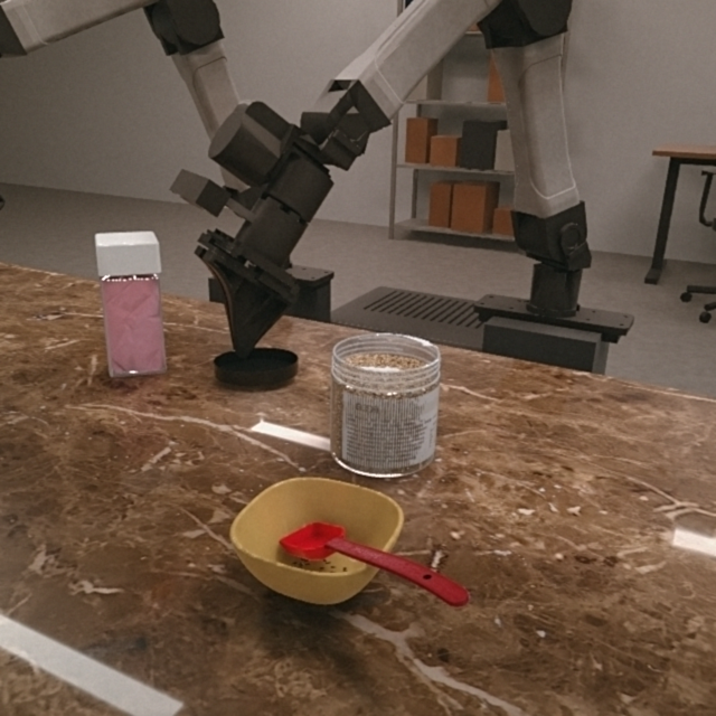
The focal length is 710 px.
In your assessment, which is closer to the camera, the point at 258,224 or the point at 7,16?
the point at 258,224

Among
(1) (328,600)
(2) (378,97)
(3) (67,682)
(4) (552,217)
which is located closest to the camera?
(3) (67,682)

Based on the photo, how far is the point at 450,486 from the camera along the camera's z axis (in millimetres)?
537

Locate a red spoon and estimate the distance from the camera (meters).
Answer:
[330,543], 0.415 meters

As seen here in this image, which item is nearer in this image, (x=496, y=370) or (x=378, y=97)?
(x=378, y=97)

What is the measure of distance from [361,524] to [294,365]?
28.3 cm

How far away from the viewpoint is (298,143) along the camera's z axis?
733 millimetres

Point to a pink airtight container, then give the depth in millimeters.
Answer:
(126, 335), 706 millimeters

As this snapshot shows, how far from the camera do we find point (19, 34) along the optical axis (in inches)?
31.99

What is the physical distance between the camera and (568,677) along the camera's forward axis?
364mm

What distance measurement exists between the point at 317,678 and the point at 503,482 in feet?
0.774

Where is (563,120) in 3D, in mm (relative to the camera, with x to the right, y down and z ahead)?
(237, -274, 823)

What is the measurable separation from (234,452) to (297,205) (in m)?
0.264

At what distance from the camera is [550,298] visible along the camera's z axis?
91.0cm

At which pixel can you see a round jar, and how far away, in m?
(370, 376), 0.518 m

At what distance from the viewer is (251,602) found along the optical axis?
411mm

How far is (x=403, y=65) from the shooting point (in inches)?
28.04

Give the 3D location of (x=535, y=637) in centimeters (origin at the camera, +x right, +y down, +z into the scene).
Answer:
(9.7, 15.3, 39.0)

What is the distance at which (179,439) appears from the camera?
598 millimetres

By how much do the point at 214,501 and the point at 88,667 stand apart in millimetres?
160
